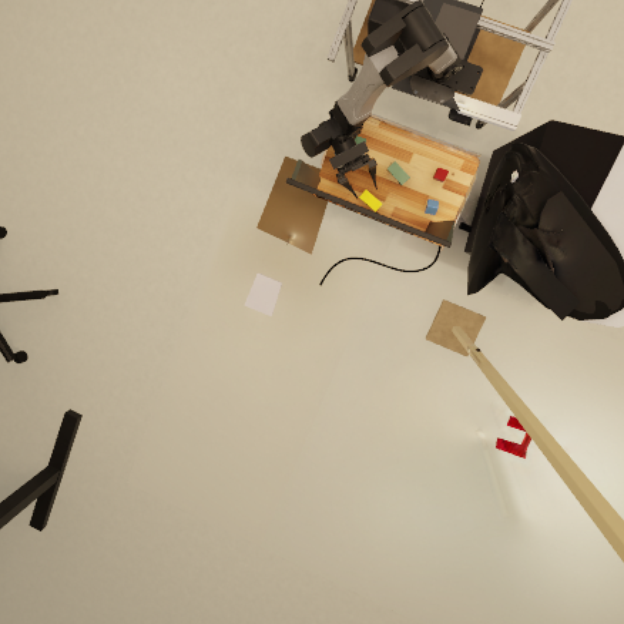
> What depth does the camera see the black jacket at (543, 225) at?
42.2 inches
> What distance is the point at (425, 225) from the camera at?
44.2 inches
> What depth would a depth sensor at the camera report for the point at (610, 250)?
43.4 inches
